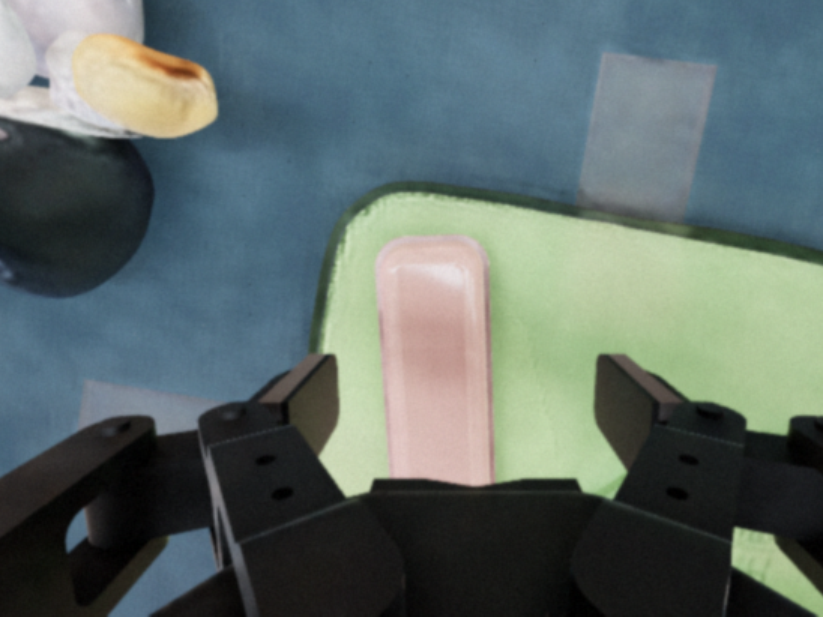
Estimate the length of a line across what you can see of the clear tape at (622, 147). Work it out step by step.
Physical size ≈ 7.0 cm
Edges: (631, 215), (660, 58)
Apparent size = √((660 − 631)² + (215 − 58)²) = 160 px
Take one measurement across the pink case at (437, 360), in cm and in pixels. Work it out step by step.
Physical size ≈ 5.2 cm
Edges: (381, 363), (492, 359)
Apparent size = √((492 − 381)² + (363 − 359)²) = 111 px
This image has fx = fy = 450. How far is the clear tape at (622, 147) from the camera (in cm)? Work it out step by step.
Distance from the camera = focal length × physical size / apparent size = 450 × 7.0 / 160 = 19.7 cm
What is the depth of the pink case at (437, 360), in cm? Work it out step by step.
Distance from the camera = focal length × physical size / apparent size = 450 × 5.2 / 111 = 21.1 cm
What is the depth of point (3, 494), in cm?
6.1
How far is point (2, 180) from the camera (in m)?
0.148
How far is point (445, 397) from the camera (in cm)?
19.5
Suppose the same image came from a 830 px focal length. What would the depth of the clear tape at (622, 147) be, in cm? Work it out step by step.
Distance from the camera = focal length × physical size / apparent size = 830 × 7.0 / 160 = 36.3 cm
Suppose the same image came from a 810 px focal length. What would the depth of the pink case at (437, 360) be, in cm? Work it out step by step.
Distance from the camera = focal length × physical size / apparent size = 810 × 5.2 / 111 = 37.9 cm
